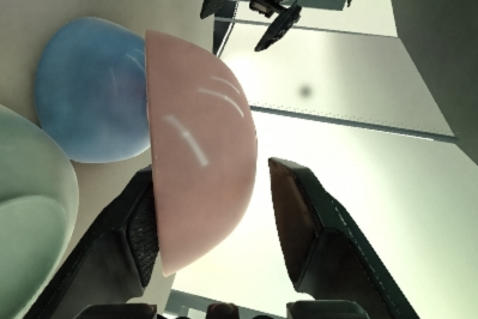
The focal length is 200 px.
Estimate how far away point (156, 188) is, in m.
0.061
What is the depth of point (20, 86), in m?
0.123
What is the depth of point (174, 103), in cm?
6.7
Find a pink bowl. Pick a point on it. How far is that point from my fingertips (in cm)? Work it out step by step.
Where the fingertips would meet: at (220, 164), depth ≈ 10.4 cm
Pink bowl: at (213, 109), depth ≈ 7.5 cm
Forward = object depth − fingertip depth = 7.5 − 10.4 = -2.9 cm
Right of the fingertips ≈ -0.2 cm
Down from the fingertips ≈ -2.5 cm
Total distance = √(forward² + right² + down²) = √((-2.9)² + (-0.2)² + (-2.5)²) = 3.8 cm
